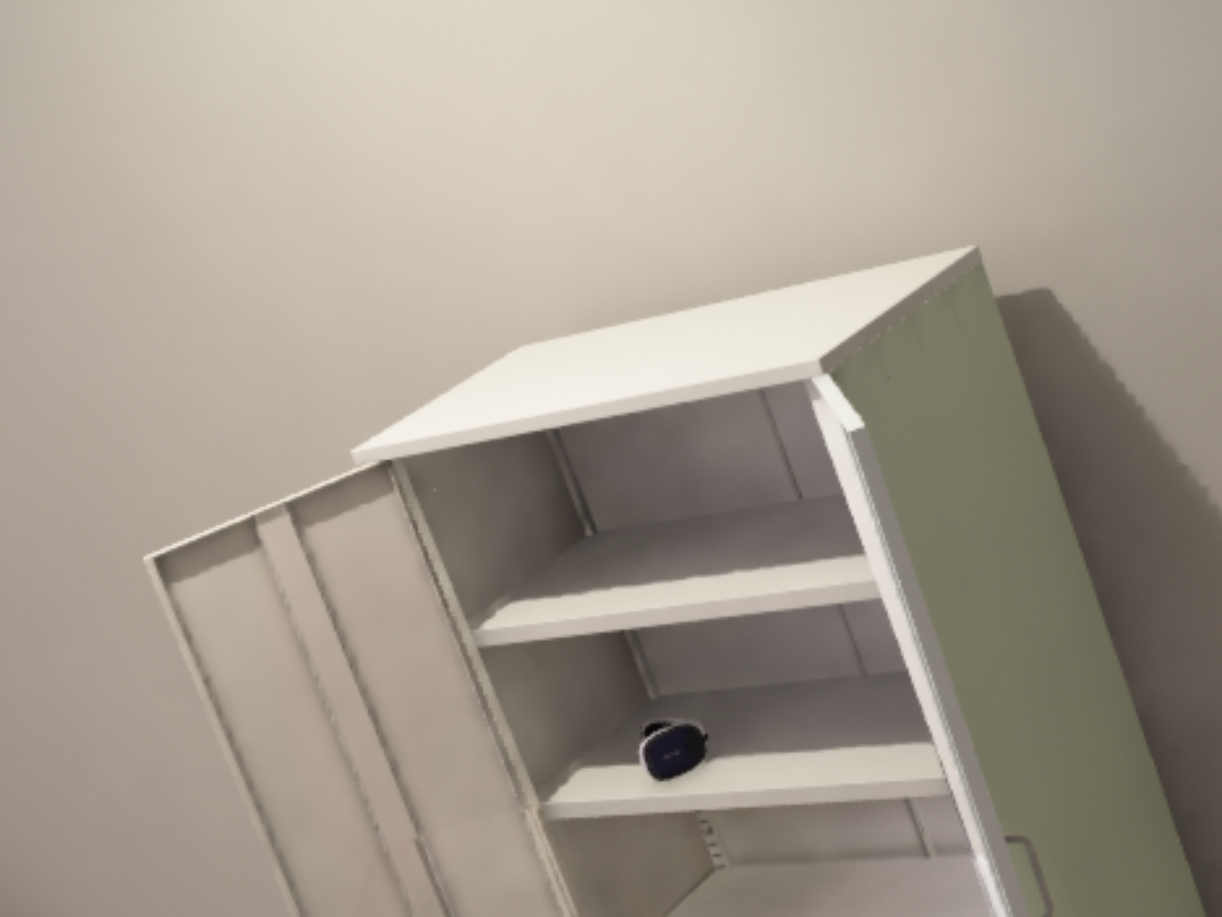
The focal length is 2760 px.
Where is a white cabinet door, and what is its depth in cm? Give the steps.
Location: (429, 868)
Endpoints: (279, 884), (516, 791)
Span in the image = √((516 − 279)² + (884 − 791)²) = 255 px
True span ≈ 35.9 cm
Distance from the camera = focal length × true span / span in the image = 2760 × 35.9 / 255 = 388.6 cm
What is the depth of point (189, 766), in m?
5.119
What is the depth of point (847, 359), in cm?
330.0
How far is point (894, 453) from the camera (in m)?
3.348
